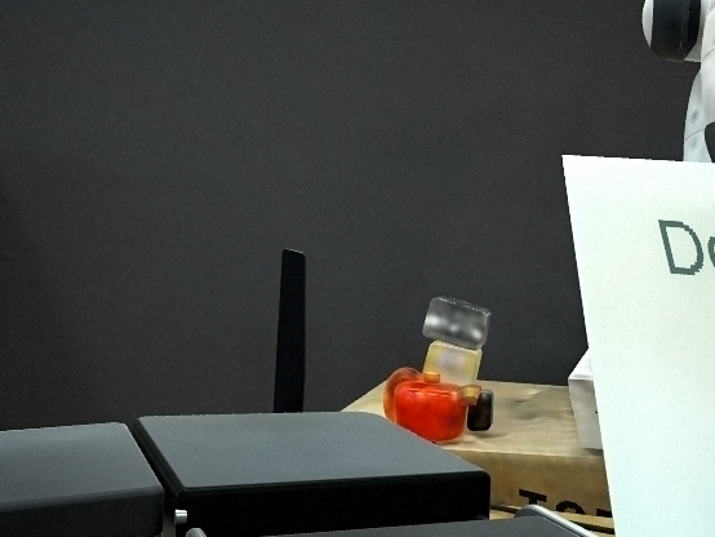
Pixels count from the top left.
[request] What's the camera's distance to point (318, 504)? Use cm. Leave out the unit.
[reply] 33.1
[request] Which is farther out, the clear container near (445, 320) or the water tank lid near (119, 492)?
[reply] clear container
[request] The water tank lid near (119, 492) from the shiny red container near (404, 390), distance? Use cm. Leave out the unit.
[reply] 129.7
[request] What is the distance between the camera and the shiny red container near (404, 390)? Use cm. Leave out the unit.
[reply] 159.1
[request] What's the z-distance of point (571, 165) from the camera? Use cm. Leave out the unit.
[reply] 54.8
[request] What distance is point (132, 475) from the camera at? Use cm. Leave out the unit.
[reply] 33.1
